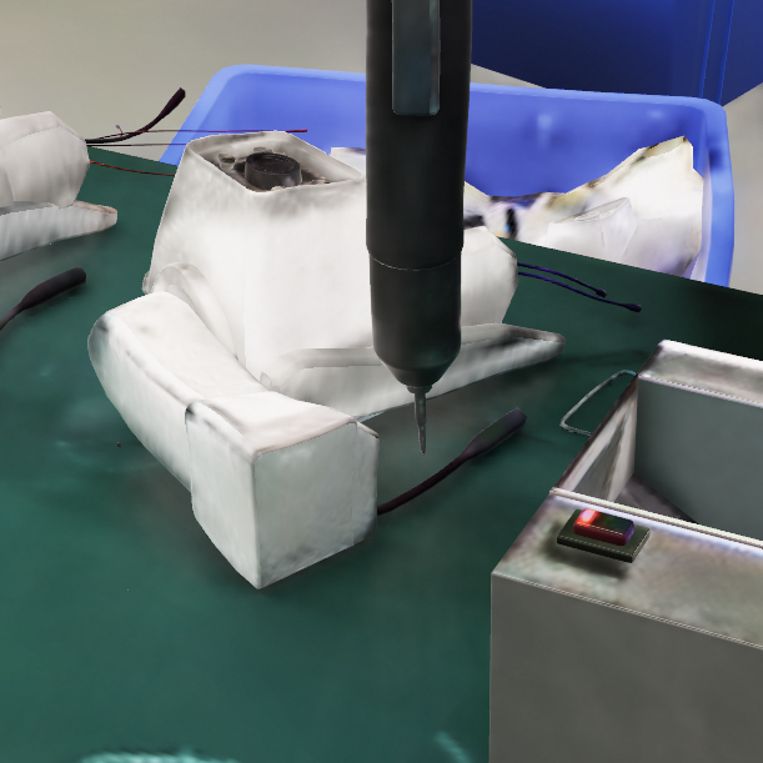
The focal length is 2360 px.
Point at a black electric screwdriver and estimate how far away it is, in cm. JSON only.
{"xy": [415, 4], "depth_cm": 79.4}
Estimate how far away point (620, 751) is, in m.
0.632
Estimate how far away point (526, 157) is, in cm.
234.8
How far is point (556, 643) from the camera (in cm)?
62.6
